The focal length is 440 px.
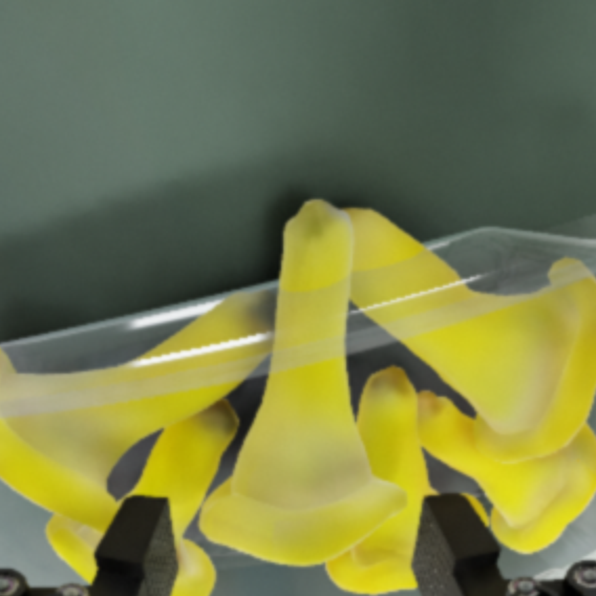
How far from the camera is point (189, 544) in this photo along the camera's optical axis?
0.349 feet

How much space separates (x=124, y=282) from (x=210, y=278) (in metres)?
0.016

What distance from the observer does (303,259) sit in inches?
2.45

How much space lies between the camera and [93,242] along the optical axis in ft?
0.241

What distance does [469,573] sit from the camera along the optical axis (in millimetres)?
54

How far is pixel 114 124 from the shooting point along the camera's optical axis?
6.4 cm

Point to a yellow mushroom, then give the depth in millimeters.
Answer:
(292, 504), 66 millimeters

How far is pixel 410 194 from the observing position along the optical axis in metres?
0.076

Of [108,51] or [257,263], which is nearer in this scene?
[108,51]

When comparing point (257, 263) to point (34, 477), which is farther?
point (257, 263)

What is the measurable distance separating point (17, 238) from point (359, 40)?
0.071m

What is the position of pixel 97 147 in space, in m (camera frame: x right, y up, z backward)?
(-0.034, 0.025, -0.066)

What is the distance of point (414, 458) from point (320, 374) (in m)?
0.037

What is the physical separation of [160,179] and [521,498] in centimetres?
10.8

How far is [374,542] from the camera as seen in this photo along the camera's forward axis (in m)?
0.094

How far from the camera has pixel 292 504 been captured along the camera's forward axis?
0.066 m

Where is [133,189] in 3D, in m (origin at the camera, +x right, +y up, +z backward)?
(-0.028, 0.018, -0.070)
